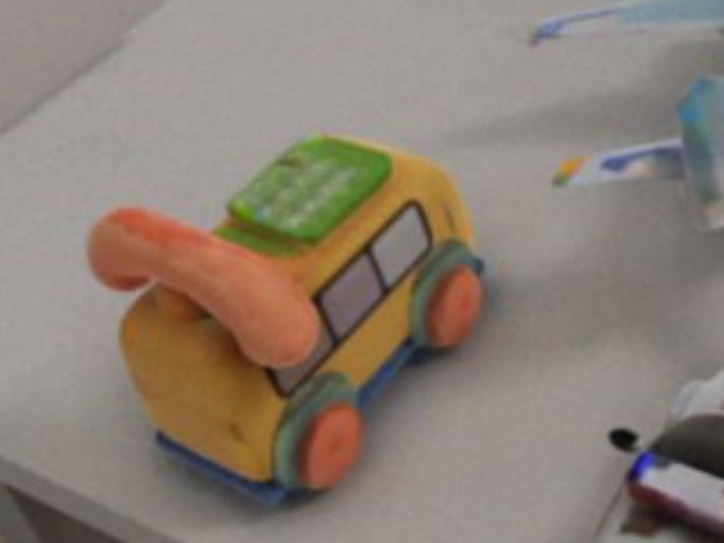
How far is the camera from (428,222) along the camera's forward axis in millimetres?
397

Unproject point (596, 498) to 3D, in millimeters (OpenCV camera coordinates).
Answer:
(68, 66, 359)

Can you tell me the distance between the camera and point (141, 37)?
0.642 metres

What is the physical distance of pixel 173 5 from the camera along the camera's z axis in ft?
2.171

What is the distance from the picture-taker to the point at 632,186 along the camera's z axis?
46.2 cm

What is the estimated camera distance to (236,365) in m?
0.348

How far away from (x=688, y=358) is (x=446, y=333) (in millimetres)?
79

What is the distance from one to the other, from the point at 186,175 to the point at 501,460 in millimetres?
221

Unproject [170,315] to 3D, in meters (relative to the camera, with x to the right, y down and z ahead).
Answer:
(-0.055, 0.013, 0.361)

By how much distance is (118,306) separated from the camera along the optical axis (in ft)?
1.569

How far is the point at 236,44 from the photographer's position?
0.614 m

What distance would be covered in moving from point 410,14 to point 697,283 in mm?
240

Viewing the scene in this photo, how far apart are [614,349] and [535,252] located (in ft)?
0.193

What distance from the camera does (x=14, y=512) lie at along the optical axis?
21.70 inches

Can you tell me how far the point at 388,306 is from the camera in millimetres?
390

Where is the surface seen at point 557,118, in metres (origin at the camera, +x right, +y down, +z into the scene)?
(0.081, -0.063, 0.506)

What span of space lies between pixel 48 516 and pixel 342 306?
24.8 centimetres
